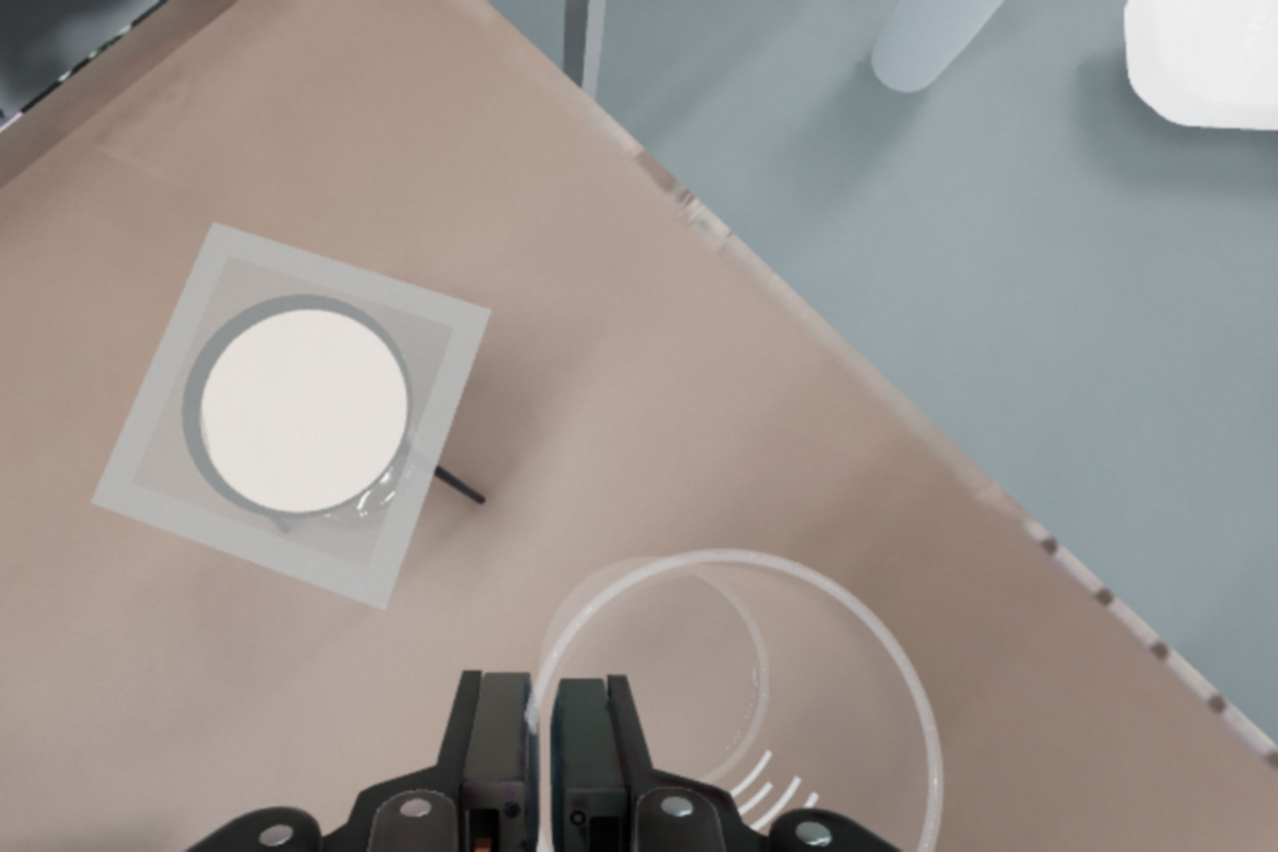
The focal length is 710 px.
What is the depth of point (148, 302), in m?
0.43
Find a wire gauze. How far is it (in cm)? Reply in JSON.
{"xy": [286, 436], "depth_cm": 28.7}
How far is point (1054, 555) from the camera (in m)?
0.40
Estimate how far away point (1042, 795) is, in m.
0.38
